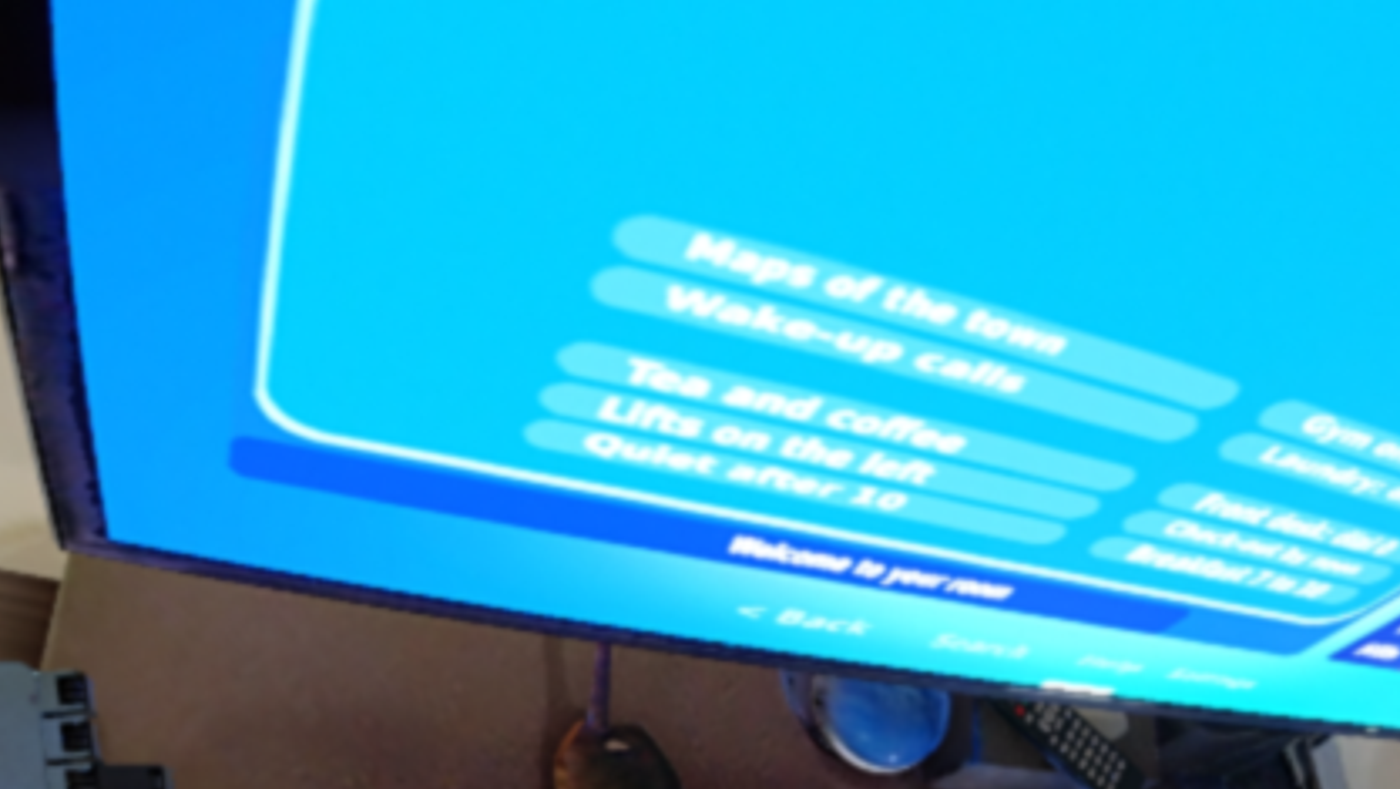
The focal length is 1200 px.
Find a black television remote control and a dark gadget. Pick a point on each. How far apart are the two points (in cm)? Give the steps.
Black television remote control: pixel (1055, 740), depth ≈ 83.8 cm
Dark gadget: pixel (599, 767), depth ≈ 79.3 cm
Offset in the image plane ≈ 33.8 cm
Depth offset = 83.8 − 79.3 = 4.5 cm
Distance = √(offset in the image plane² + depth offset²) = √(33.8² + 4.5²) = 34.1 cm
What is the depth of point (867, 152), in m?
0.307
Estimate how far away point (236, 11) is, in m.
0.271
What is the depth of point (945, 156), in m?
0.306
